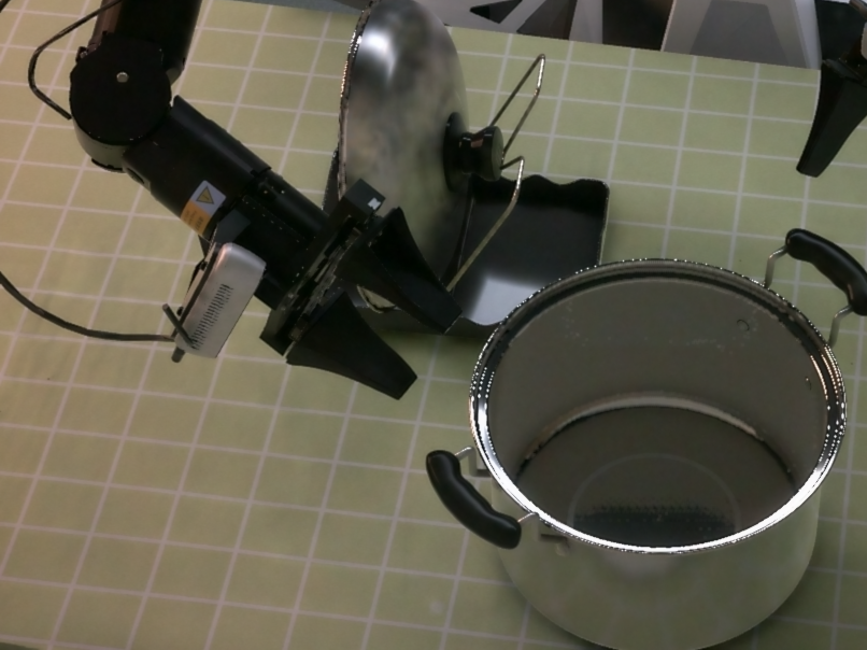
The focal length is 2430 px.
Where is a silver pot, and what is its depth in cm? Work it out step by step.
Pixel: (643, 410)
Endpoints: (581, 638), (688, 260)
Size in the image = √((688 - 581)² + (638 - 260)²) = 393 px
Actual size ≈ 24.5 cm
Distance from the camera = focal length × actual size / size in the image = 2430 × 24.5 / 393 = 151.5 cm
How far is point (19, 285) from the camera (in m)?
1.691
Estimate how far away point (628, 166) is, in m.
1.759
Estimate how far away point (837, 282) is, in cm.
148.5
